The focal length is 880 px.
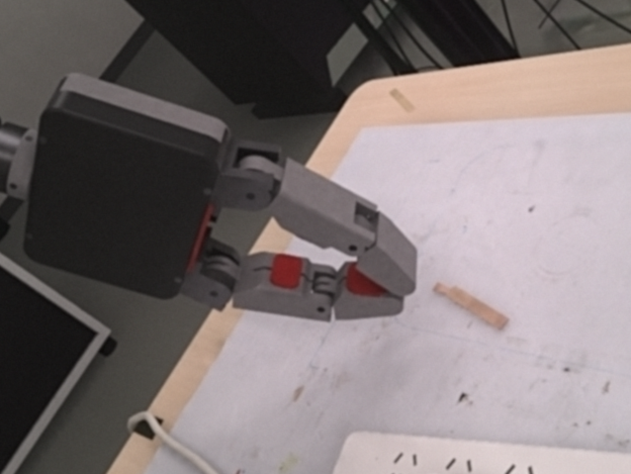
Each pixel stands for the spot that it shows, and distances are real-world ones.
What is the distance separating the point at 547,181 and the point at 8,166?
0.382 metres

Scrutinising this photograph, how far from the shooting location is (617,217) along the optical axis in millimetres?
584

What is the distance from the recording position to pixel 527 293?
598mm

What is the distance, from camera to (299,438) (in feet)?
2.195

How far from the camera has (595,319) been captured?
0.545 meters

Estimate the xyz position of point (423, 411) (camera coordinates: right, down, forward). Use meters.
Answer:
(0.074, 0.118, 0.598)

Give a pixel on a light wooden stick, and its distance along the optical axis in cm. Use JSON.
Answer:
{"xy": [486, 311], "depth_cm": 61.2}

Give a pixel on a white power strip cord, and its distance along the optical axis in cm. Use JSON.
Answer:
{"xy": [209, 473], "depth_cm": 70.2}

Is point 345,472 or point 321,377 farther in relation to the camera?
point 321,377

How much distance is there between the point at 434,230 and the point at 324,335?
126mm

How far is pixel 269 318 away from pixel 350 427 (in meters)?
0.187

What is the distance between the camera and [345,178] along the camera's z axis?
86.0 centimetres

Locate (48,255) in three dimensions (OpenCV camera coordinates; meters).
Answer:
(-0.186, 0.013, 0.613)

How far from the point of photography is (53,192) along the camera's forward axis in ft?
1.870

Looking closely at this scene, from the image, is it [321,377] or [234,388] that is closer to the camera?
[321,377]

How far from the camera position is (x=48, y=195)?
0.572 m

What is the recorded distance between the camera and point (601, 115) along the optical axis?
65.8cm

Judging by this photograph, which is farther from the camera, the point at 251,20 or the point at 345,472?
the point at 251,20

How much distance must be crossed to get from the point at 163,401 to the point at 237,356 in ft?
0.393
